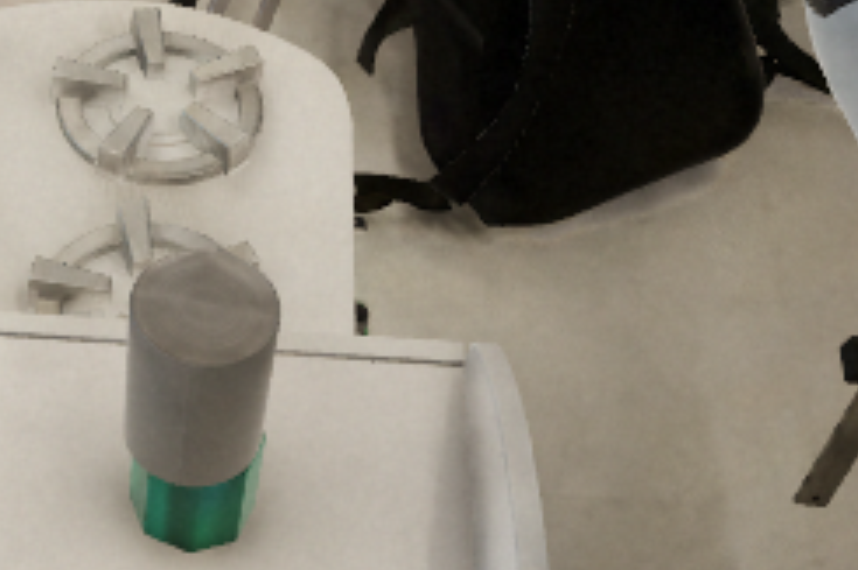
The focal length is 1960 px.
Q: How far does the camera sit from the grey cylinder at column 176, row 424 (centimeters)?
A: 56.9 cm
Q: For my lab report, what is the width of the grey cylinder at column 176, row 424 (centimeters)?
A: 4.2 cm
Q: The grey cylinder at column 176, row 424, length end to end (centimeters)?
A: 7.3 cm
